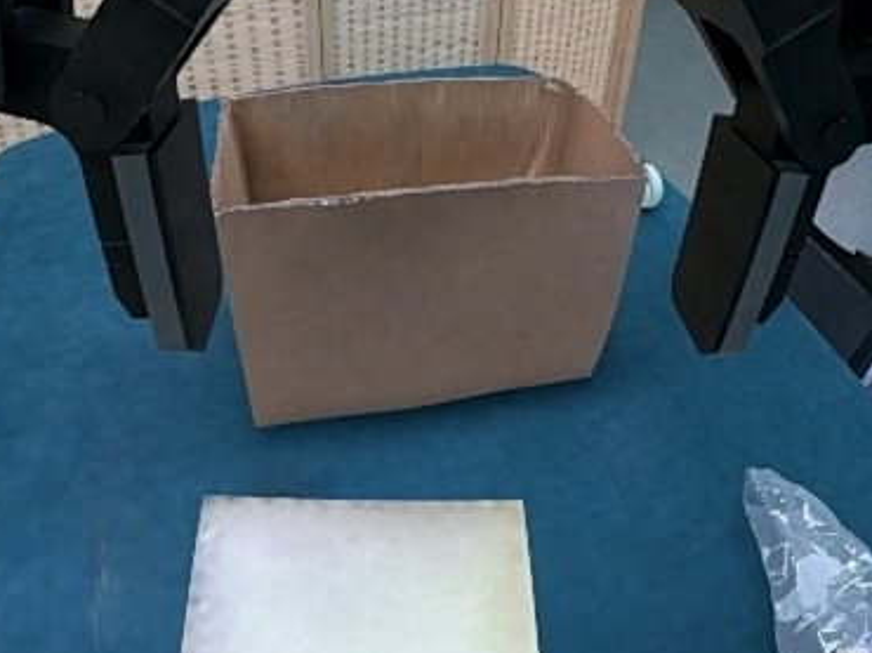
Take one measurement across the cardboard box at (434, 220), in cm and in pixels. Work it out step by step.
Real size ≈ 20.4 cm
Endpoints: (417, 80), (457, 400)
Size in pixels = √((457 − 417)² + (400 − 80)²) = 322 px
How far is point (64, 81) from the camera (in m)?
0.074
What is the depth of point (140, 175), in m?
0.084
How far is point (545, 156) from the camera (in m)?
0.446
